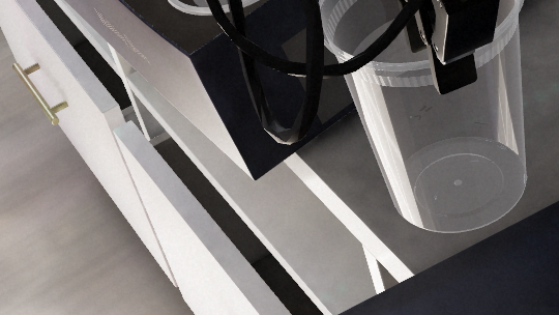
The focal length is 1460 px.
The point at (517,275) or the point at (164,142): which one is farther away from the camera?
The farther one is the point at (164,142).
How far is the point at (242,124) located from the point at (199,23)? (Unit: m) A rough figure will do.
Around 0.19 metres, point to point.
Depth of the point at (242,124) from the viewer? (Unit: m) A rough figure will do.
Approximately 0.92 metres.
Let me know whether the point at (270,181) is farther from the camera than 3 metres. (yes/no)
no
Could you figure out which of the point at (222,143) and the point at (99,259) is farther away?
The point at (99,259) is the farther one.
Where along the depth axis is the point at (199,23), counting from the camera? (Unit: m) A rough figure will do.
1.09 metres.
